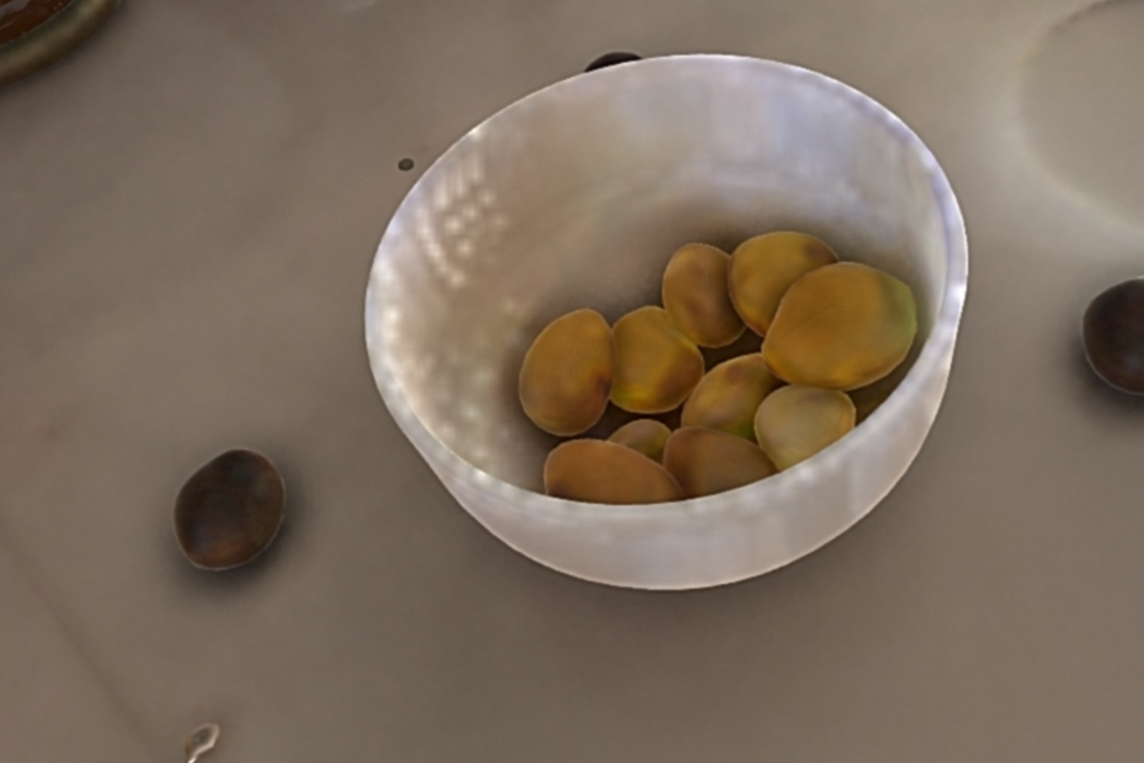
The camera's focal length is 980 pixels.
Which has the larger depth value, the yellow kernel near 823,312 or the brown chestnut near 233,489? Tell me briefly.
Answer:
The brown chestnut.
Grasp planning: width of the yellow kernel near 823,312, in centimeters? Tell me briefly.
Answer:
Something like 2.7 centimeters.
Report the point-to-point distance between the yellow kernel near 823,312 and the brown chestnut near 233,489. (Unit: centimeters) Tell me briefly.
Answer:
Just about 14.0 centimeters.
